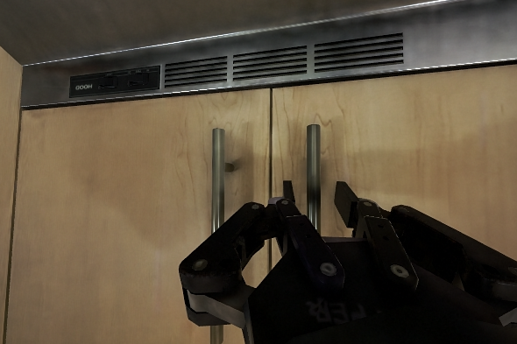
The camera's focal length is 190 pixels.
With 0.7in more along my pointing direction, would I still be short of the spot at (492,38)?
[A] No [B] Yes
B
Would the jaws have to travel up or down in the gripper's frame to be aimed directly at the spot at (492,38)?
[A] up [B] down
A
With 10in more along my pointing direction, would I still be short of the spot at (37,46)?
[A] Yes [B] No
B
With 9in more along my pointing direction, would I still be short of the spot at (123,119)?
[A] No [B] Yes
A
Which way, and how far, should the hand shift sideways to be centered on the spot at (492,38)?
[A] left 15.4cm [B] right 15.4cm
B
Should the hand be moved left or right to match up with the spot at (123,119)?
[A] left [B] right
A
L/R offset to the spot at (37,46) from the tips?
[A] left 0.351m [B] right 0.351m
A
